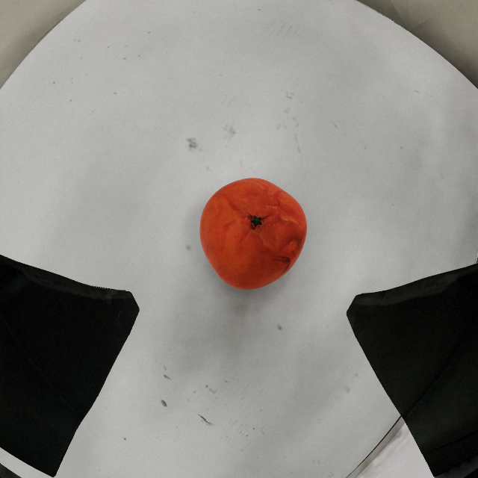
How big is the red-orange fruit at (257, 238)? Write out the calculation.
Real size ≈ 6.0 cm
Edges: (213, 194), (289, 270)
Apparent size = √((289 − 213)² + (270 − 194)²) = 107 px
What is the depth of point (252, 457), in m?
0.17
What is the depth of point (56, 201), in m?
0.19
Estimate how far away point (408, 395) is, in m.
0.05
